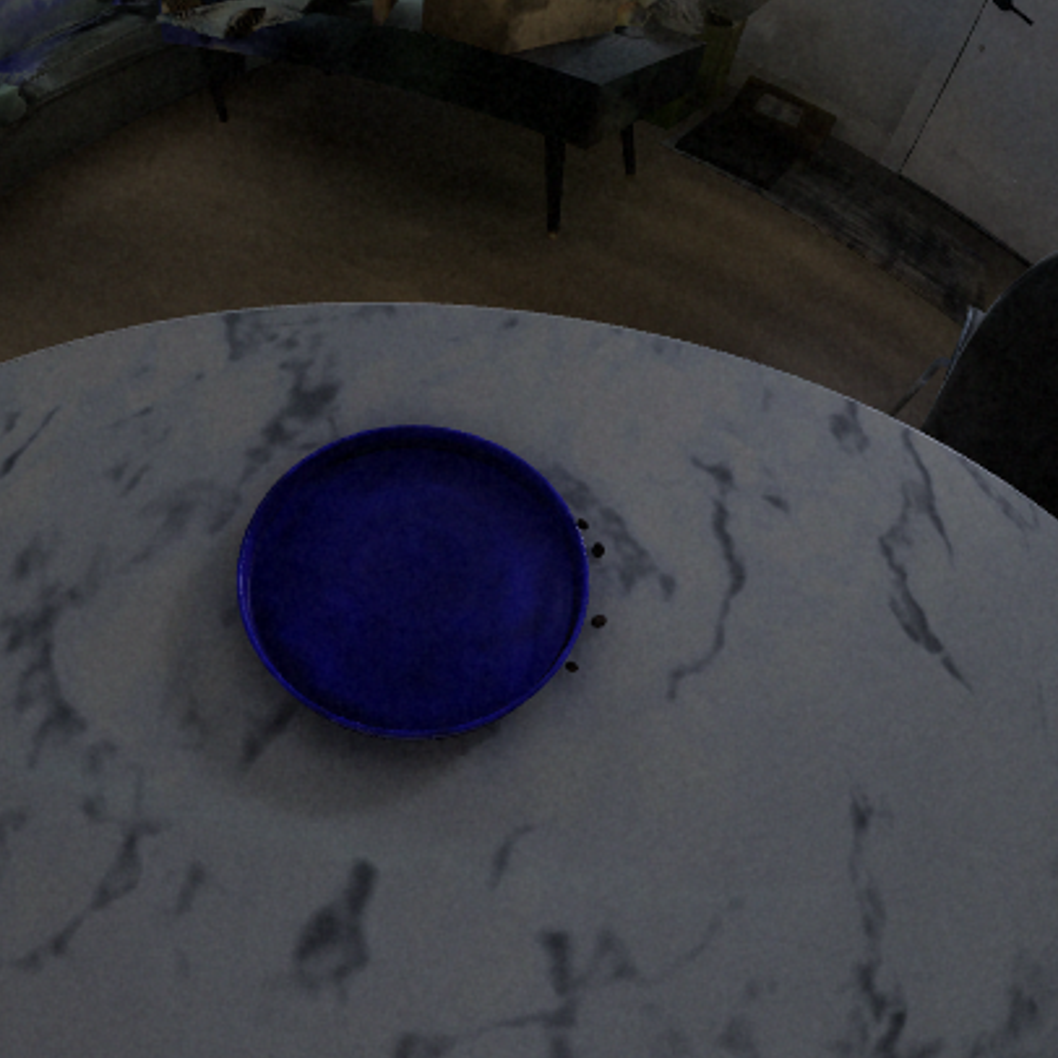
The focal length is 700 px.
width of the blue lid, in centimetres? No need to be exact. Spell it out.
Nine centimetres
